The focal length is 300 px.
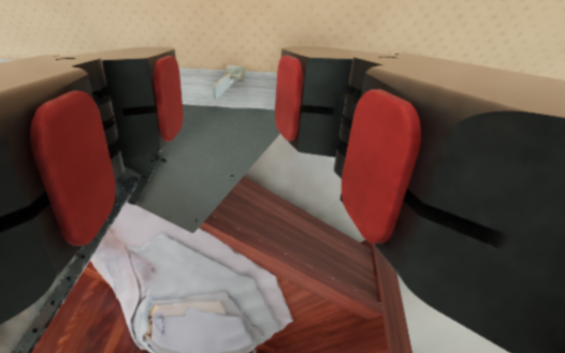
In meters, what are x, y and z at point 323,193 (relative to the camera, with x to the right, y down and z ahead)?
(0.149, 0.072, 1.234)

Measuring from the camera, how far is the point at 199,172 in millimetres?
645

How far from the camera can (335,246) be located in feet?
3.958

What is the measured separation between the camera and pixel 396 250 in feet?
0.232

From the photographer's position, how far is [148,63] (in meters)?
0.108

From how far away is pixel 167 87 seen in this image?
0.121 meters

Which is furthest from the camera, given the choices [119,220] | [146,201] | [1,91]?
[119,220]

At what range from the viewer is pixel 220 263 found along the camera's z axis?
972 millimetres

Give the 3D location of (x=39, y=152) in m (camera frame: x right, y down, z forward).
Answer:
(-0.046, -0.004, 0.051)

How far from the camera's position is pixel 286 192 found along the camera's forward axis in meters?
1.246

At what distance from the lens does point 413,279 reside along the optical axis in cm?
6.8

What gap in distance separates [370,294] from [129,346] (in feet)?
3.254

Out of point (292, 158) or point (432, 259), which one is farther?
point (292, 158)

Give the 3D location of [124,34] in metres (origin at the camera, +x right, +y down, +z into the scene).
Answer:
(-0.097, -0.086, 0.173)

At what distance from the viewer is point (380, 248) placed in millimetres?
77

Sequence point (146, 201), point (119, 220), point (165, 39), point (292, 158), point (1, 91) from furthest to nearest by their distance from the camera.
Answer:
point (292, 158)
point (119, 220)
point (146, 201)
point (165, 39)
point (1, 91)

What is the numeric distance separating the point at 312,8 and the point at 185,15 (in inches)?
2.70

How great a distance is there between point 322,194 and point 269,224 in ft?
0.950

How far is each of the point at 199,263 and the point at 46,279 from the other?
97.9 cm

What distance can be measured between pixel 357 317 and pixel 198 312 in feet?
1.920

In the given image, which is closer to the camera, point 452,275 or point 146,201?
point 452,275

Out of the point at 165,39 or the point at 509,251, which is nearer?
the point at 509,251
